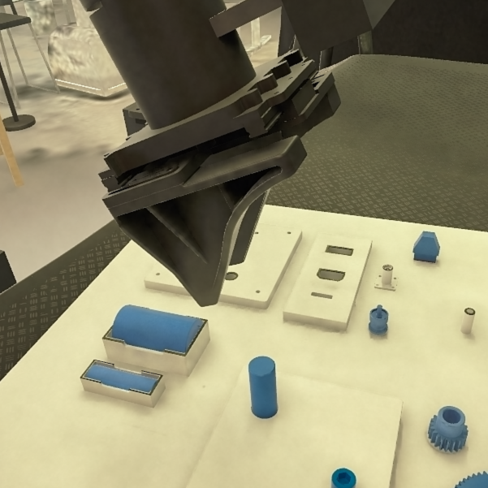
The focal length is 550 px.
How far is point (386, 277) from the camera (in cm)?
44.9
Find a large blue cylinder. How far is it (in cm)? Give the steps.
Location: (154, 337)
Edge pixels: (113, 321), (194, 338)
Size in pixels = sqrt((194 - 113)^2 + (338 - 321)^2) = 83 px
Actual size ≈ 5.9 cm
Distance = focal length * actual size / size in pixels = 550 * 5.9 / 83 = 39.1 cm
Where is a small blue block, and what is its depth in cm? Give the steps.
Location: (426, 253)
Edge pixels: (424, 261), (428, 231)
Size in pixels = sqrt((428 - 424)^2 + (261 - 231)^2) = 30 px
Actual size ≈ 2.7 cm
Distance = focal length * actual size / size in pixels = 550 * 2.7 / 30 = 49.5 cm
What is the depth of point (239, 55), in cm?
24.4
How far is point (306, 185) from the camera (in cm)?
61.9
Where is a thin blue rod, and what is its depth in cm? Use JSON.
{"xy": [140, 382], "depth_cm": 36.4}
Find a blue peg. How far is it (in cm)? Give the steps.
Location: (265, 377)
Edge pixels: (250, 388), (276, 386)
Size in pixels = sqrt((276 - 250)^2 + (388 - 386)^2) = 26 px
Actual size ≈ 1.6 cm
Distance = focal length * actual size / size in pixels = 550 * 1.6 / 26 = 33.8 cm
